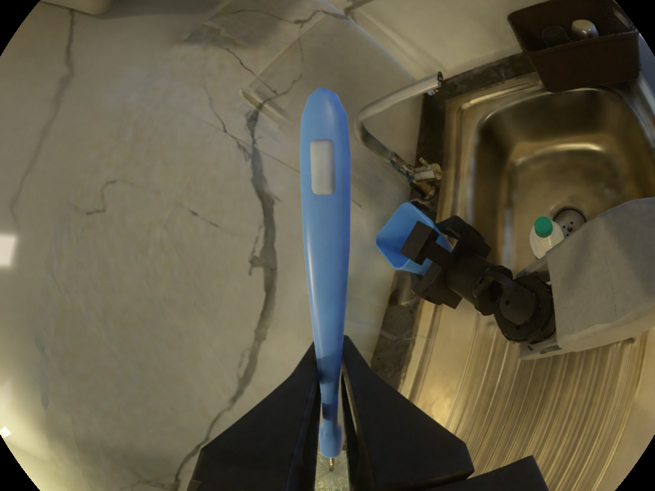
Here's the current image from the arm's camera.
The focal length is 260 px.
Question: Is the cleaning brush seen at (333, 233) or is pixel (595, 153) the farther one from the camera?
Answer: My answer is pixel (595, 153).

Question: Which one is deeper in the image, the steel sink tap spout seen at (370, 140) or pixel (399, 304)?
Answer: Farther: pixel (399, 304)

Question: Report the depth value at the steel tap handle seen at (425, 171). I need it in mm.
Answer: Depth: 409 millimeters.

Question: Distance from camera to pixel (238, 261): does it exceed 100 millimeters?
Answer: yes

